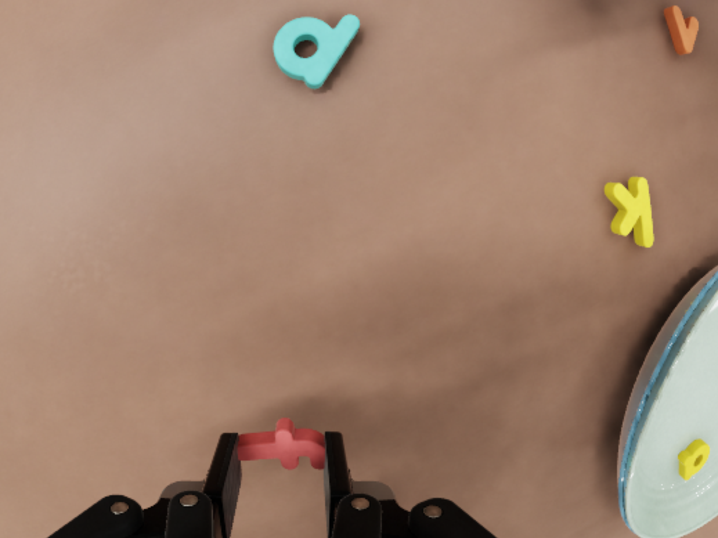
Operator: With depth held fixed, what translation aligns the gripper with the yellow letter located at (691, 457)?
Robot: The move is 25.3 cm to the right and 4.9 cm down.
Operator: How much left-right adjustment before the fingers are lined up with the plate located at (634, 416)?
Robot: Estimate: 16.8 cm to the right.
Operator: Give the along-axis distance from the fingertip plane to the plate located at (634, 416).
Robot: I'd say 1.2 cm.
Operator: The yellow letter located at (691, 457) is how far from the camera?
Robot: Somewhere near 18.9 cm.
